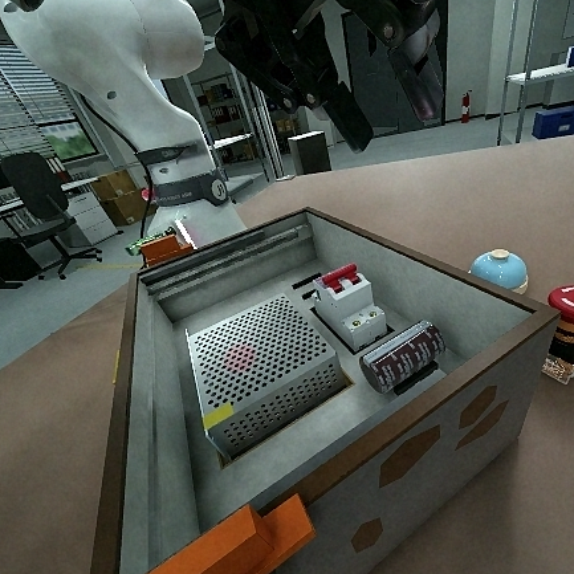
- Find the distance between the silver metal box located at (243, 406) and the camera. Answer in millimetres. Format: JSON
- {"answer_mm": 187}
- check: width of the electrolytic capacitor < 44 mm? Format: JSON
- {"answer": true}
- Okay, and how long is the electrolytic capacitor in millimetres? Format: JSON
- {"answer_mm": 64}
